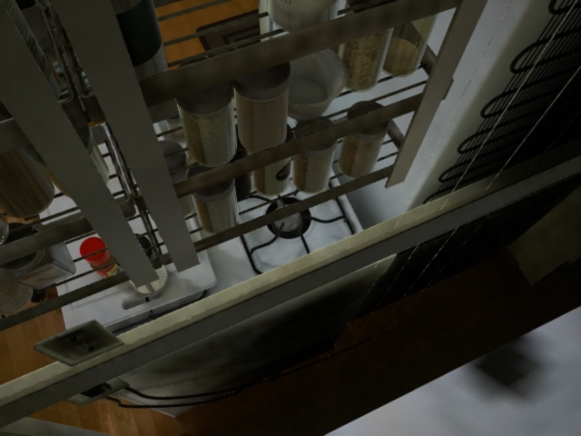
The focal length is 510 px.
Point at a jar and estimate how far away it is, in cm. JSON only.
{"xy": [263, 133], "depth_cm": 42.4}
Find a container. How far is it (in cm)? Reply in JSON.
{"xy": [54, 271], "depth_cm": 47.9}
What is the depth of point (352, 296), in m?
1.183
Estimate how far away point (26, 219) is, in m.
0.420
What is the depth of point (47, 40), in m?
1.356
